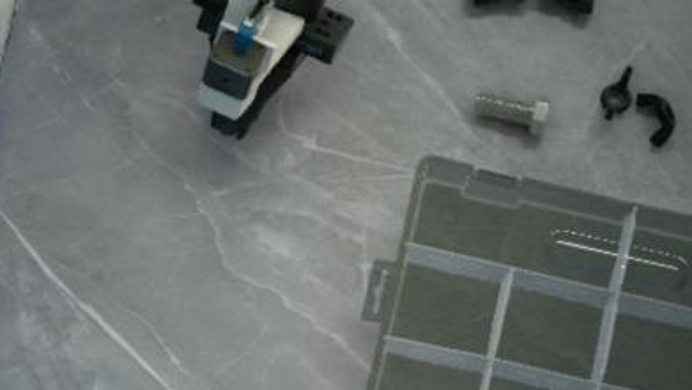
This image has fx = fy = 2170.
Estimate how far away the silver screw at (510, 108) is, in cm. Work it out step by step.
Real size ≈ 5.1 cm
Opposite edges: (478, 100), (548, 118)
Size in the image = √((548 - 478)² + (118 - 100)²) = 72 px
Depth = focal length · real size / size in the image = 2170 · 5.1 / 72 = 153.7 cm
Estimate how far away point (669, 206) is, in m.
1.515
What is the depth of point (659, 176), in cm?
151.9
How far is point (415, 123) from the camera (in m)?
1.531
